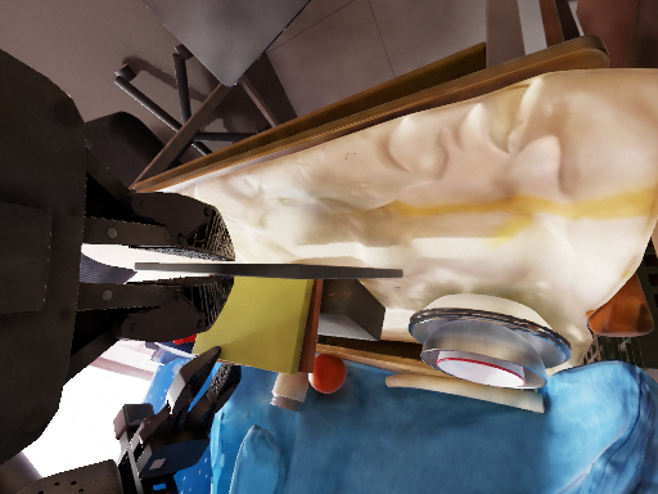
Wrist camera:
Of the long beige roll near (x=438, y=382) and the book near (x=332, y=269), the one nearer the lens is the book.
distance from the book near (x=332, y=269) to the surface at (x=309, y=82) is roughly 964 mm
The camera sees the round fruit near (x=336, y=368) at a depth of 495 mm.
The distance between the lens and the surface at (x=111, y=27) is 1004 mm.
